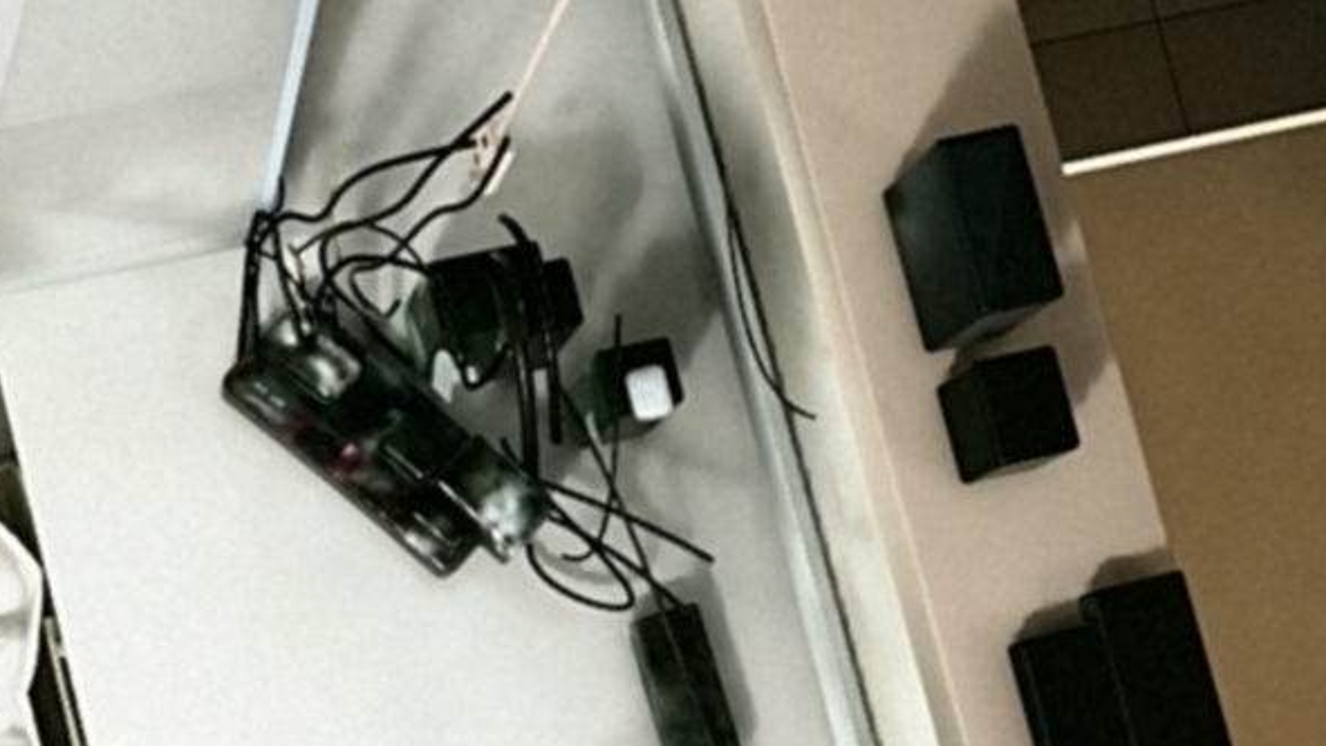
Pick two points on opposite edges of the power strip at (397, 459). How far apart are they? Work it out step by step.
True span ≈ 25.7 cm
Edges: (267, 329), (502, 564)
Span in the image = √((502 - 267)² + (564 - 329)²) = 332 px
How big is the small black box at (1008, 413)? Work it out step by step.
True span ≈ 8.3 cm
Edges: (947, 431), (1068, 397)
Span in the image = √((1068 - 947)² + (431 - 397)²) = 126 px
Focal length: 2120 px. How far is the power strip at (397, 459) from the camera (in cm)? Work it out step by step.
Depth = focal length · true span / span in the image = 2120 · 25.7 / 332 = 164.1 cm
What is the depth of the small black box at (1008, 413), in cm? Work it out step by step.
Depth = focal length · true span / span in the image = 2120 · 8.3 / 126 = 139.7 cm
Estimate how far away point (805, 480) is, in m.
1.700
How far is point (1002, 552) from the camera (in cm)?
145.0
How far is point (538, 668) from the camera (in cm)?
167.5
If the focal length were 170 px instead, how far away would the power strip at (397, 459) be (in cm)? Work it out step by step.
Depth = focal length · true span / span in the image = 170 · 25.7 / 332 = 13.2 cm
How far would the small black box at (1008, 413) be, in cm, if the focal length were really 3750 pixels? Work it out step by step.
Depth = focal length · true span / span in the image = 3750 · 8.3 / 126 = 247.0 cm
